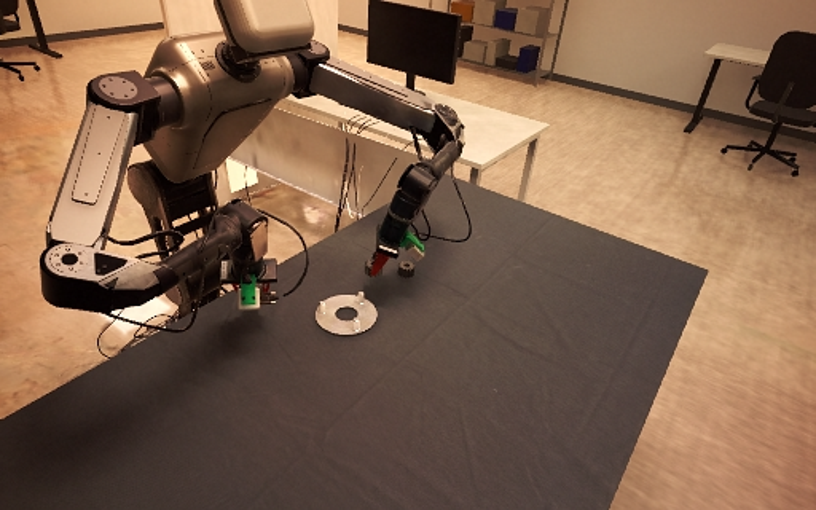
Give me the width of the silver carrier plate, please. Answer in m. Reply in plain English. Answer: I'd put it at 0.14 metres.
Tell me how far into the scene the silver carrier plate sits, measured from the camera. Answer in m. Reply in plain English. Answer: It's 1.20 metres away.
